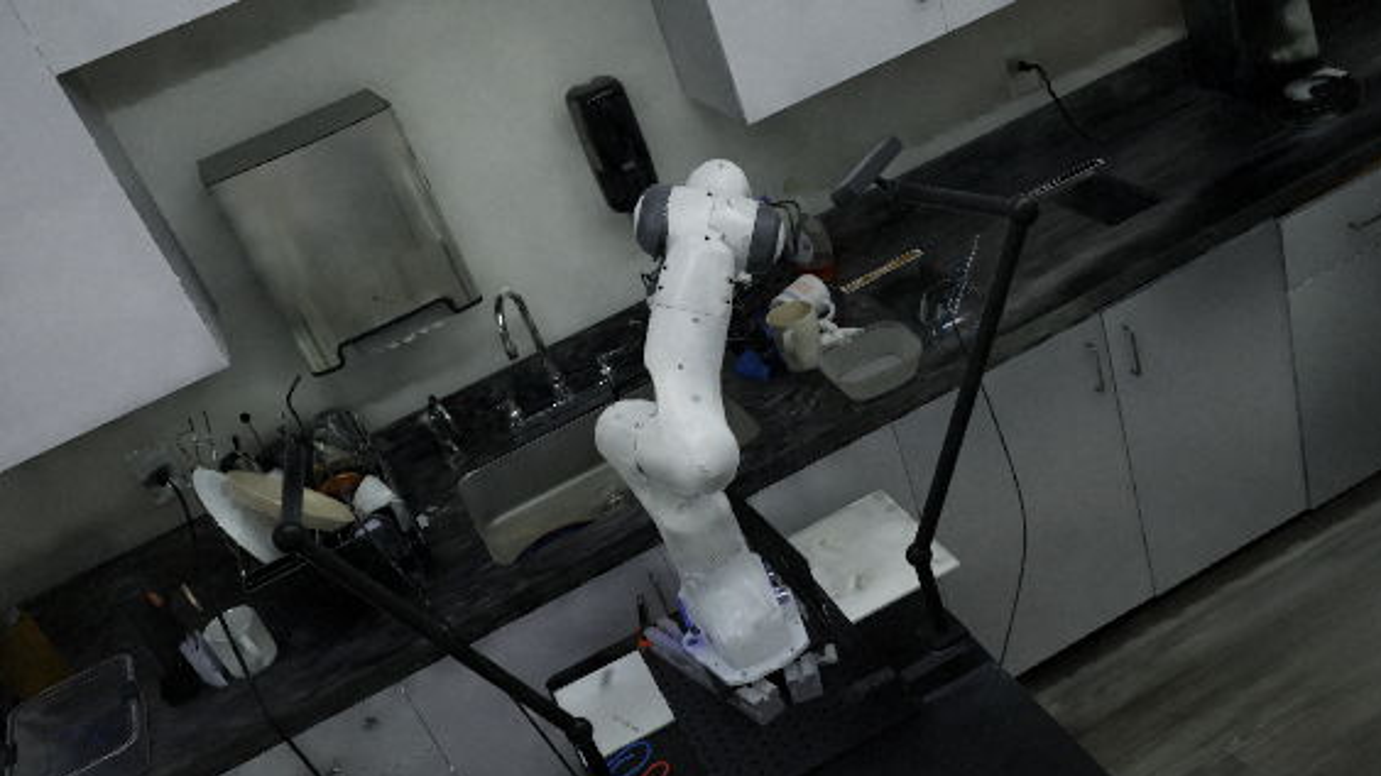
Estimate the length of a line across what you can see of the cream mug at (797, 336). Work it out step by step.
Physical size ≈ 13.4 cm
Opposite edges: (786, 304), (808, 369)
Size in pixels = sqrt((808 - 786)^2 + (369 - 304)^2) = 69 px
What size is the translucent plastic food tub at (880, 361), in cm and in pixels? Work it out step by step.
Physical size ≈ 17.8 cm
Opposite edges: (830, 381), (917, 337)
Size in pixels = sqrt((917 - 830)^2 + (381 - 337)^2) = 97 px
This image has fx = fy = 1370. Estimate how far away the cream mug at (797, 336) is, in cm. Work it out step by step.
Distance from the camera = focal length * physical size / size in pixels = 1370 * 13.4 / 69 = 266.1 cm
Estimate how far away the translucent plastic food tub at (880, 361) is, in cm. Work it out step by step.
Distance from the camera = focal length * physical size / size in pixels = 1370 * 17.8 / 97 = 251.4 cm
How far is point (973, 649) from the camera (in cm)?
201.8
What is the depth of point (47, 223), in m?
2.030
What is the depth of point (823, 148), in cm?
285.6
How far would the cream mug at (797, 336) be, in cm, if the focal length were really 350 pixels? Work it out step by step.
Distance from the camera = focal length * physical size / size in pixels = 350 * 13.4 / 69 = 68.0 cm
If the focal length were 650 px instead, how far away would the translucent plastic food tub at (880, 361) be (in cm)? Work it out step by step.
Distance from the camera = focal length * physical size / size in pixels = 650 * 17.8 / 97 = 119.3 cm
